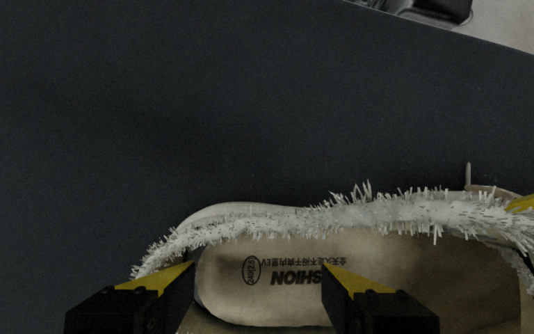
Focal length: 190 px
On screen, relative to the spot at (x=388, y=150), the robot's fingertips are lower.
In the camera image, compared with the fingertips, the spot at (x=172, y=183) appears higher.
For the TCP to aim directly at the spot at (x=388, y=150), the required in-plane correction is 10.1 cm to the right and 8.0 cm up.
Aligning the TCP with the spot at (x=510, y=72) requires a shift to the right.
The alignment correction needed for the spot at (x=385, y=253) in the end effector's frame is 8.5 cm to the right and 0.7 cm up.
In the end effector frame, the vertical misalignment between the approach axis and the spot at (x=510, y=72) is 14.8 cm up.
